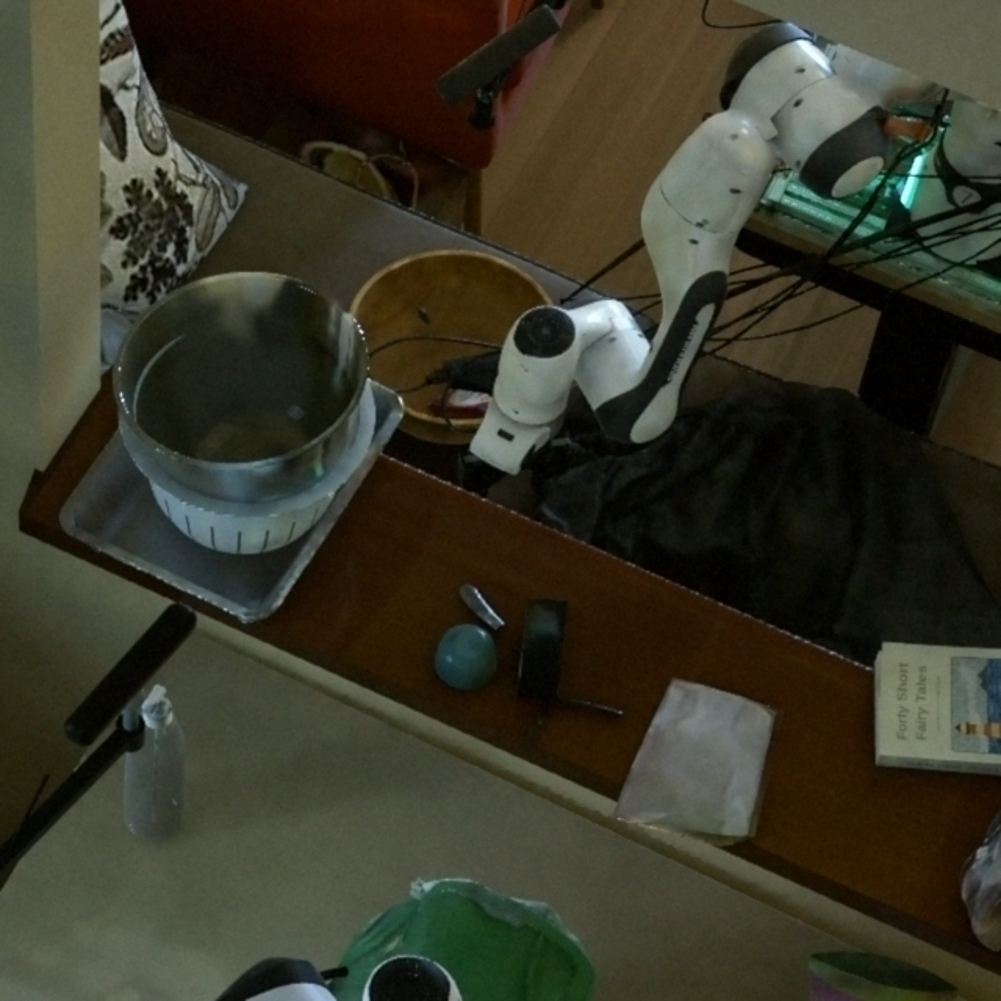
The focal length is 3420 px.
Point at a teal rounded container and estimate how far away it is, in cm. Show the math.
Position in the image: (455, 665)
Edges: (465, 624), (465, 689)
Span in pixels = 689 − 624 = 65 px
True span ≈ 6.7 cm
Depth = focal length × true span / span in pixels = 3420 × 6.7 / 65 = 352.5 cm
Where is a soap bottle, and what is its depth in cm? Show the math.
Position in the image: (143, 806)
Edges: (125, 763), (186, 763)
Span in pixels = 186 − 125 = 61 px
True span ≈ 6.1 cm
Depth = focal length × true span / span in pixels = 3420 × 6.1 / 61 = 342.0 cm
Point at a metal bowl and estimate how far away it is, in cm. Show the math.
Position in the image: (294, 373)
Edges: (115, 354), (358, 414)
Span in pixels = √((358 − 115)² + (414 − 354)²) = 250 px
True span ≈ 25.9 cm
Depth = focal length × true span / span in pixels = 3420 × 25.9 / 250 = 354.3 cm
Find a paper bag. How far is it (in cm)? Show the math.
Position in the image: (678, 762)
Edges: (641, 747), (767, 780)
Span in pixels = √((767 − 641)² + (780 − 747)²) = 130 px
True span ≈ 13.2 cm
Depth = focal length × true span / span in pixels = 3420 × 13.2 / 130 = 347.3 cm
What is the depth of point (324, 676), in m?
3.664
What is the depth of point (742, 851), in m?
3.446
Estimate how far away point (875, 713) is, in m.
3.522
